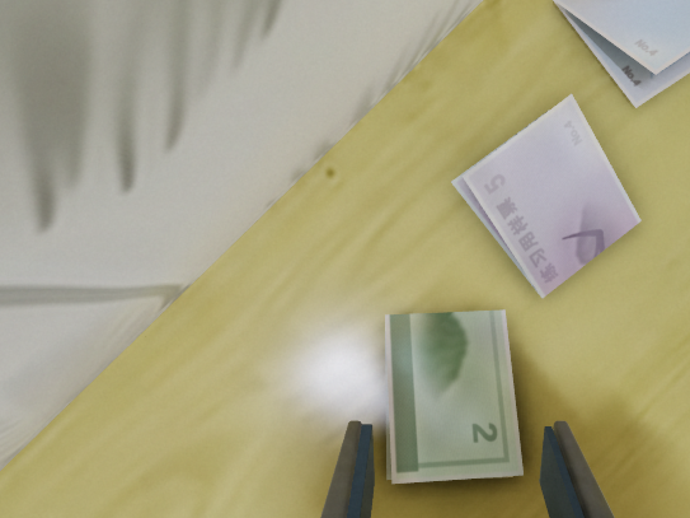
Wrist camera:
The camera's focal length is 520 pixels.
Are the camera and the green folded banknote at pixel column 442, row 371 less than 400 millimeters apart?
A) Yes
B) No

A

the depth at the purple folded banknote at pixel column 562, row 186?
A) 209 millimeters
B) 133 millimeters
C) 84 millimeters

A

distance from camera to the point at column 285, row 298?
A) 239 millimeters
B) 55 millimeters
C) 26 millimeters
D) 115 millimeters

A

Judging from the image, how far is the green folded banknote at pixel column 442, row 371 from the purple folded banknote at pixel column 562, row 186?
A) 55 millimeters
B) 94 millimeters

B

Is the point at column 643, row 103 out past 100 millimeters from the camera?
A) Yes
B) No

A

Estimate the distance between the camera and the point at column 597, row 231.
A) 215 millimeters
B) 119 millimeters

A

